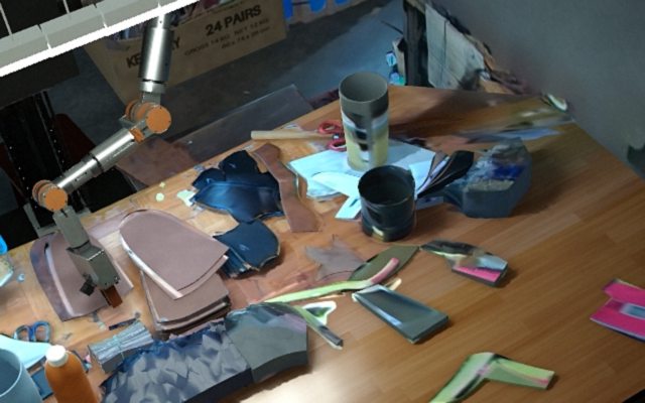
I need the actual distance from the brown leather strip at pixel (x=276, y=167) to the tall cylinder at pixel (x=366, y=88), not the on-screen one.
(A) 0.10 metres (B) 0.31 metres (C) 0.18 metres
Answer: B
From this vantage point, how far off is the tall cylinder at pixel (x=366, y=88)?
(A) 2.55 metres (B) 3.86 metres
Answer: A
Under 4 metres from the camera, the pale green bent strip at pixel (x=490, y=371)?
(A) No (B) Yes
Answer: B
